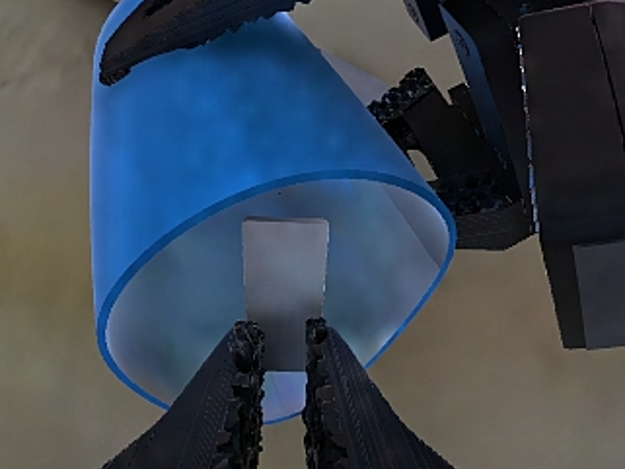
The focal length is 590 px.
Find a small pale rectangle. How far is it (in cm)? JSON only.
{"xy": [289, 294], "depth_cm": 8.8}
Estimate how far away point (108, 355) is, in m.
0.092
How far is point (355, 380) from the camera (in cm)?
7.1
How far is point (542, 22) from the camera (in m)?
0.080
